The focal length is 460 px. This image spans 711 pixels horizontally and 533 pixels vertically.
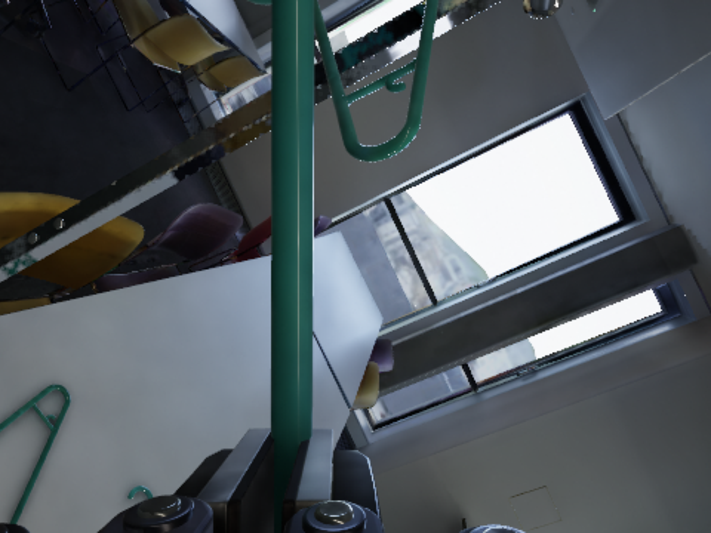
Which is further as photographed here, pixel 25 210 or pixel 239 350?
pixel 239 350

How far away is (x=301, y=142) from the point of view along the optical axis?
8.5 cm

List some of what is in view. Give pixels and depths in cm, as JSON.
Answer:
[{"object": "green hanger", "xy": [291, 317], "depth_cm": 8.6}]

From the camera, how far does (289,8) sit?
0.084 metres

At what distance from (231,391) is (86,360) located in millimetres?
441

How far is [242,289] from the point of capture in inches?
59.31

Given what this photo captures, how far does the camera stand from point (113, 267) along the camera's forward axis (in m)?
1.147

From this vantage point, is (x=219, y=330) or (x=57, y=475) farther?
(x=219, y=330)

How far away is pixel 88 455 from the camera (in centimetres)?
73.9

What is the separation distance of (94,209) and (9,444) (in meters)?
0.395

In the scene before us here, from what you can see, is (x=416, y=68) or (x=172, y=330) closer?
(x=416, y=68)

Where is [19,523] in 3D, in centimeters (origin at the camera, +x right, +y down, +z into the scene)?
(-45.0, 34.4, 60.5)

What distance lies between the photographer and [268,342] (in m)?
1.518

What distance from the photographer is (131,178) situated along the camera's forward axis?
49.3 centimetres

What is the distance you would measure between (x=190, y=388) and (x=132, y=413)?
191 mm

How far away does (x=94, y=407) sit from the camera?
78.8 cm

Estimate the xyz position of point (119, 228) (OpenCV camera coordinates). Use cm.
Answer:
(-56.1, -8.9, 107.1)

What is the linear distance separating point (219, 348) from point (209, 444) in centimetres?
27.7
